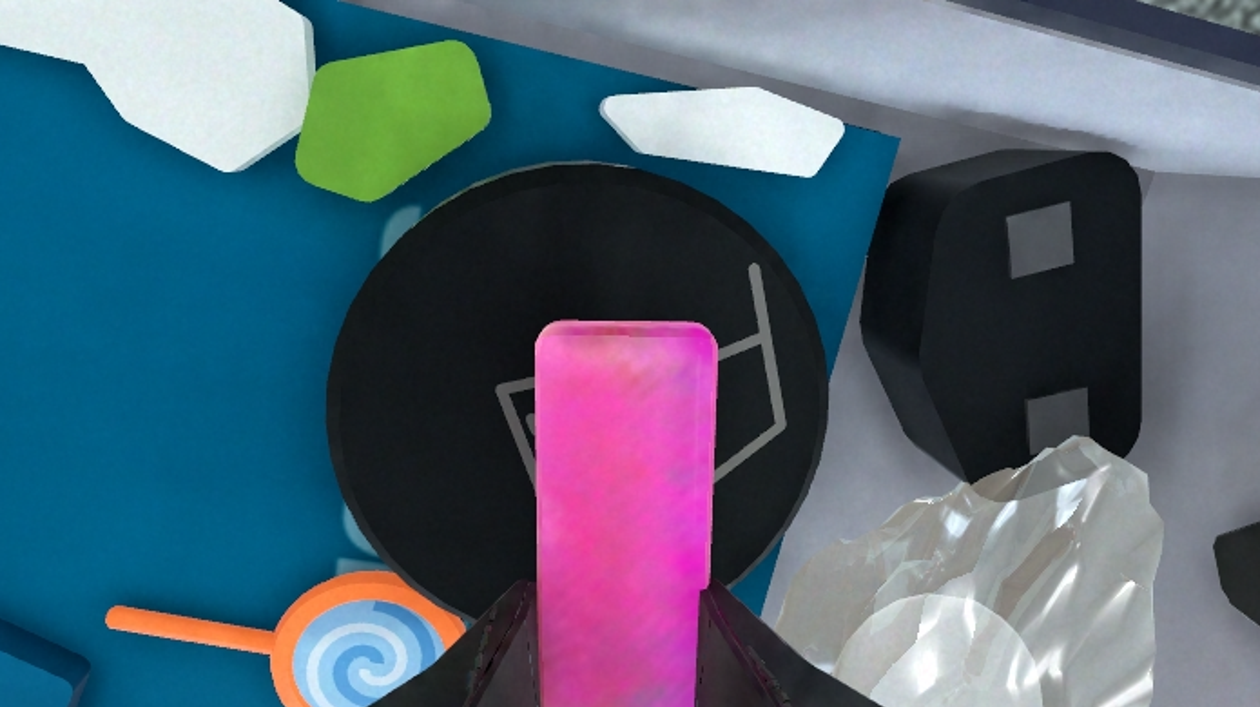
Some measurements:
Q: How much is the width of the flat white polygon near [742, 127]? I need it in m.
A: approximately 0.013 m
Q: What gripper opening do I need for the flat green polygon near [370, 104]? I need it in m.
A: approximately 0.021 m
Q: Tell me how far into the scene the flat green polygon near [370, 104] sits, measured from the camera. I need it in m.
A: approximately 0.144 m
Q: So how far is the black block near [1007, 285] from the flat white polygon near [742, 127]? I need it in m.
A: approximately 0.058 m
Q: Roughly how long would you say the flat green polygon near [370, 104] is? I need it in m.
A: approximately 0.033 m
